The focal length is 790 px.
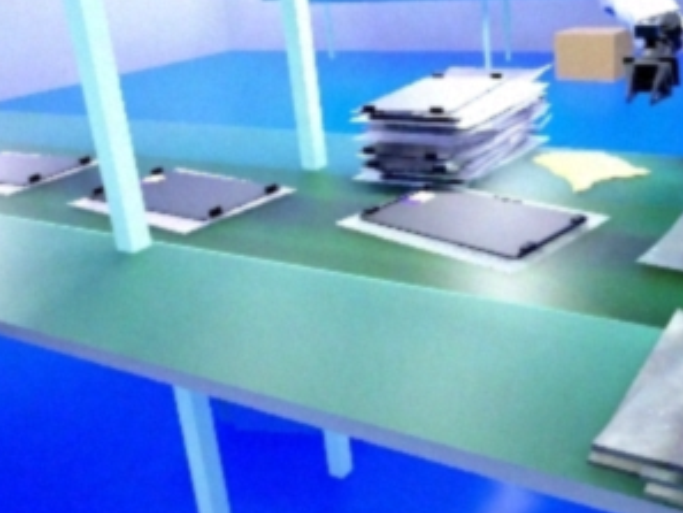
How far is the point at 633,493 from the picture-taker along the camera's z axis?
0.650 meters

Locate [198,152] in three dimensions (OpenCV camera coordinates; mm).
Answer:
(-335, -250, 1947)

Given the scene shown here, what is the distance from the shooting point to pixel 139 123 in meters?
2.370

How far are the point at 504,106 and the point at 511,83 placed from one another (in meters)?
0.134

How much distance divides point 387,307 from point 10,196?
1.052 metres

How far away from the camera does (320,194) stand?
1.532m

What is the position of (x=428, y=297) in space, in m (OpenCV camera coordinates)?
(0.117, 0.054, 1.047)

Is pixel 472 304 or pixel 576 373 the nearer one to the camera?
pixel 576 373

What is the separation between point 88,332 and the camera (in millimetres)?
1079

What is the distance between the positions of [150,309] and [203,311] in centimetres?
8.0

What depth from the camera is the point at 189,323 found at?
1066 millimetres

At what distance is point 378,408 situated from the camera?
822mm

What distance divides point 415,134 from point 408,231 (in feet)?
1.188

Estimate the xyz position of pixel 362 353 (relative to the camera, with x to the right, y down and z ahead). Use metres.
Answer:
(0.027, 0.111, 0.933)

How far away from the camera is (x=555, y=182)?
4.712 ft

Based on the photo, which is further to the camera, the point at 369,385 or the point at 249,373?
the point at 249,373

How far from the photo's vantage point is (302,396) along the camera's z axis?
2.829ft

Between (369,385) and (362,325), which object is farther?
(362,325)

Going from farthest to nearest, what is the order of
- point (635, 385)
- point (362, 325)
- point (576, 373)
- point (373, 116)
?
point (373, 116), point (362, 325), point (576, 373), point (635, 385)

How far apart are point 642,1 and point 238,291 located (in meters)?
1.079

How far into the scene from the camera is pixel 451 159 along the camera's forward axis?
1477 mm

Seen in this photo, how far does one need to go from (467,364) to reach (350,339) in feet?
0.519

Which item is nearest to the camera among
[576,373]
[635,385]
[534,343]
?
[635,385]
